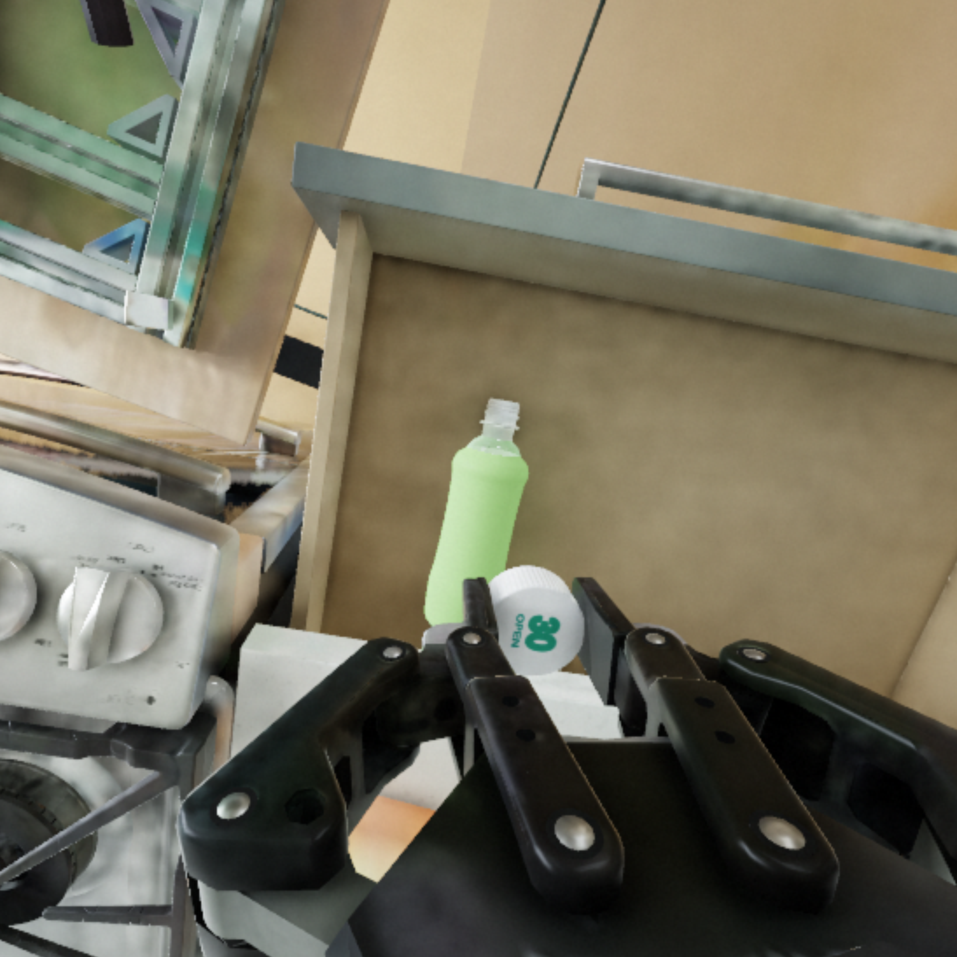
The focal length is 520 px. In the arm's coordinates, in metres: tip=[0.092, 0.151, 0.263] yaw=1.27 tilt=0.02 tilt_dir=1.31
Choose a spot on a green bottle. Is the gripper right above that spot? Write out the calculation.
Green bottle: pixel (461, 548)
Spot straight below the gripper: (456, 461)
Error right in the picture ≈ 0.003 m
Error up in the picture ≈ -0.070 m
Picture right, in the arm's axes = (cos(yaw), sin(yaw)) = (cos(1.27), sin(1.27)) = (0.296, 0.955)
Picture up, in the arm's axes = (-sin(yaw), cos(yaw)) = (-0.955, 0.296)
Move = error right × picture right + error up × picture up = 0.003 × (0.296, 0.955) + (-0.070) × (-0.955, 0.296) = (0.068, -0.018) m
Target = tip + move = (0.092, 0.151) + (0.068, -0.018) = (0.160, 0.133) m
Length of the move = √(0.068² + (-0.018)²) = 0.070 m
Lined up (within 0.02 m)? 0.070 ≥ 0.02, so no
